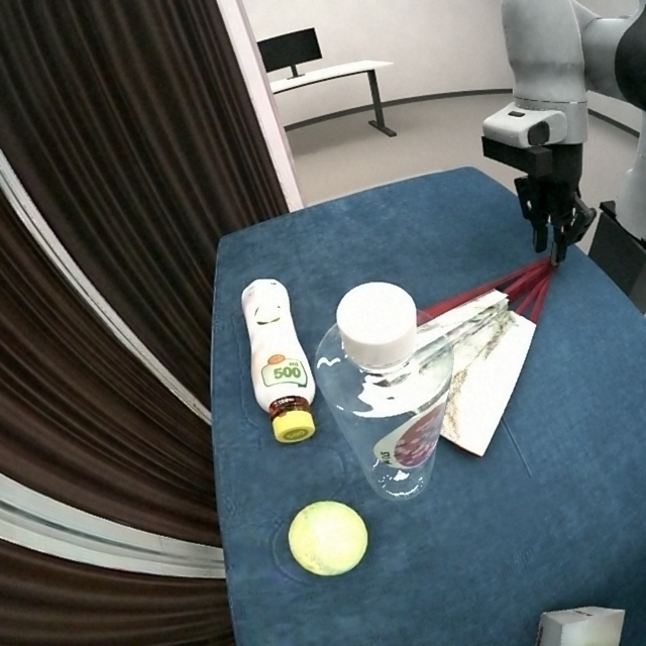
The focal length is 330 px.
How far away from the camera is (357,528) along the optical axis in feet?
0.73

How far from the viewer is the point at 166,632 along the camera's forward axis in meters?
0.28

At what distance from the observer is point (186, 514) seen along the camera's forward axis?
0.44 metres

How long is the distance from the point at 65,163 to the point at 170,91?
8.88 inches

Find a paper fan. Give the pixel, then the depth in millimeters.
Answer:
[480, 322], 357 millimeters

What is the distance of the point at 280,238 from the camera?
1.964ft

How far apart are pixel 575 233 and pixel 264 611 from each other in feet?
1.70

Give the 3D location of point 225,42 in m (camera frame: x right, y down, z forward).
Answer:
(-0.179, -0.515, 0.431)

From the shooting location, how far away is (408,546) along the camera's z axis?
240mm

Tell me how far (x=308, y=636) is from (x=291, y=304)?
1.362 ft

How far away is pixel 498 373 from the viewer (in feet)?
1.04

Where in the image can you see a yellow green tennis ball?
(330, 537)

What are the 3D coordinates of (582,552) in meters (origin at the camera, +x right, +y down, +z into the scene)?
(0.238, 0.210, 0.180)

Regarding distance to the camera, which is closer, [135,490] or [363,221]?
[135,490]

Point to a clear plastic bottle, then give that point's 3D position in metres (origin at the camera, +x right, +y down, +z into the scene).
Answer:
[387, 439], at (0.028, 0.051, 0.135)

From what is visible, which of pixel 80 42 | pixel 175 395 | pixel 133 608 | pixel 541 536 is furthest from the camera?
pixel 175 395

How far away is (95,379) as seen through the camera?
0.44 meters

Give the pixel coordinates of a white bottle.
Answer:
(279, 362)

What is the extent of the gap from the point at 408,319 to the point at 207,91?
1.964ft

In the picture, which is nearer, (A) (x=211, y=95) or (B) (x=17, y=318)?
(B) (x=17, y=318)

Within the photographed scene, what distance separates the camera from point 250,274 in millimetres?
546
